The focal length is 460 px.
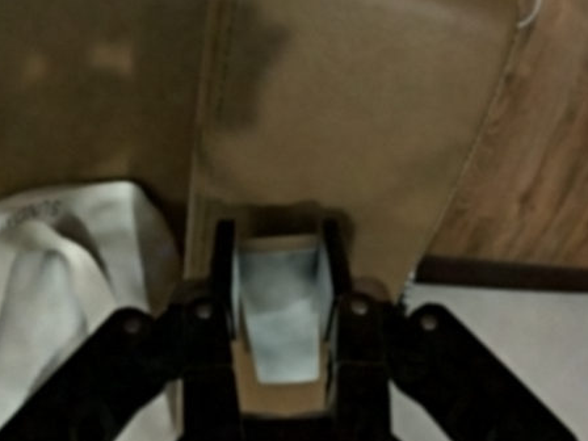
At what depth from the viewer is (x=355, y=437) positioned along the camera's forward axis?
0.09m

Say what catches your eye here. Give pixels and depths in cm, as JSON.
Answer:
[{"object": "small rectangular block", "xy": [289, 272], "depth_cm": 15.5}]

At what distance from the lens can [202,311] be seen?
0.378 feet

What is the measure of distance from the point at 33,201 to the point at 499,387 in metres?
0.44

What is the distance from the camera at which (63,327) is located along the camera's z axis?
354 millimetres

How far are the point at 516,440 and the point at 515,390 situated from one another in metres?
0.01

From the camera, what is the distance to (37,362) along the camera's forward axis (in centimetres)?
33.2

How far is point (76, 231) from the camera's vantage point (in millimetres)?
394

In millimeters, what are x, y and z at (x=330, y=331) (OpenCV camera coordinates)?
(11, 33, 136)

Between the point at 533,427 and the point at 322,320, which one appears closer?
the point at 533,427

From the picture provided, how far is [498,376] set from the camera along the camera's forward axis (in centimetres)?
10.2

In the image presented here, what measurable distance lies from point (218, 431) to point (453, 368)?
0.06 meters

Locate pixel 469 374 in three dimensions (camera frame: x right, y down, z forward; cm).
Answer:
(4.3, 3.8, 10.3)

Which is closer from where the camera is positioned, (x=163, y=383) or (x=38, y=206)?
(x=163, y=383)

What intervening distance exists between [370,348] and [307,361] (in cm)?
9.4

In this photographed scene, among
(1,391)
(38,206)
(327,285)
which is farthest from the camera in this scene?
(38,206)

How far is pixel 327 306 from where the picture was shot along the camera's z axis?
0.443 feet

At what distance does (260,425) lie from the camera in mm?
93
